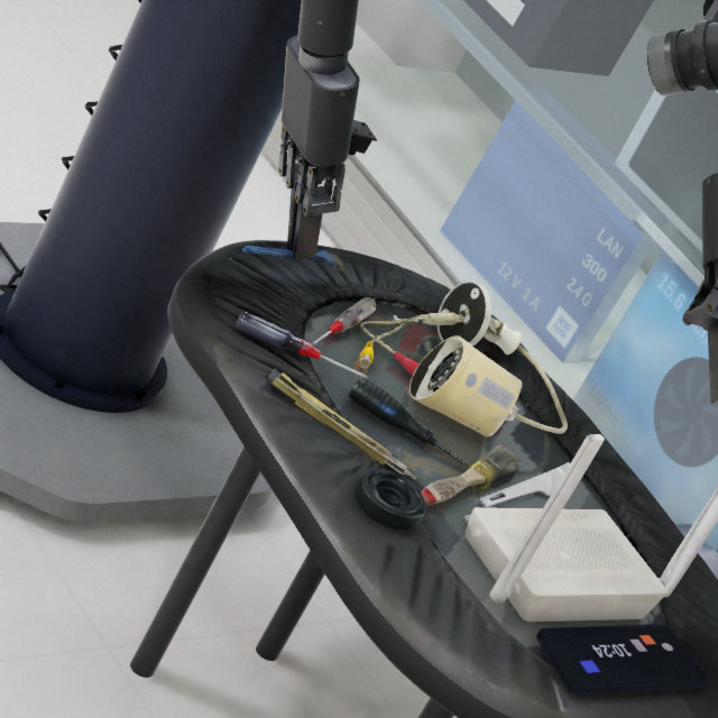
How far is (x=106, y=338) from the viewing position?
2.37 meters

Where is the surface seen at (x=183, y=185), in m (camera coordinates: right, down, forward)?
(-0.182, -0.180, 2.271)

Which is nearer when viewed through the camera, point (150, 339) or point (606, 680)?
point (606, 680)

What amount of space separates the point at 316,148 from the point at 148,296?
500mm

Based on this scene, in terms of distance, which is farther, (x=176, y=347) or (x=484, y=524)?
(x=176, y=347)

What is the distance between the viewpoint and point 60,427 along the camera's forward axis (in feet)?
7.70

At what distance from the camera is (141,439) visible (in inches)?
94.38

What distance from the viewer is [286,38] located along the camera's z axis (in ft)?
7.22

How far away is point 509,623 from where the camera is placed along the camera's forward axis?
1752 mm

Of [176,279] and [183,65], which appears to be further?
[176,279]

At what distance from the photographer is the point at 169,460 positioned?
2.39m

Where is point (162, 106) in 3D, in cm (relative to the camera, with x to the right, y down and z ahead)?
(-20.0, -25.7, 222.9)

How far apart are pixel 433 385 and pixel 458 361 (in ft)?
0.11

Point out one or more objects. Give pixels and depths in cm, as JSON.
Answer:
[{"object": "white router", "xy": [588, 544], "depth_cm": 183.9}, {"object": "black screwdriver", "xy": [388, 410], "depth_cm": 190.6}, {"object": "black phone", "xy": [661, 660], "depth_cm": 177.5}]

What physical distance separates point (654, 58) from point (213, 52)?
1.552ft

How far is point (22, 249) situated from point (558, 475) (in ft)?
2.93

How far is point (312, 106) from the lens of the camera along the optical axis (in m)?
1.88

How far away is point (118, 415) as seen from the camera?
2.41 m
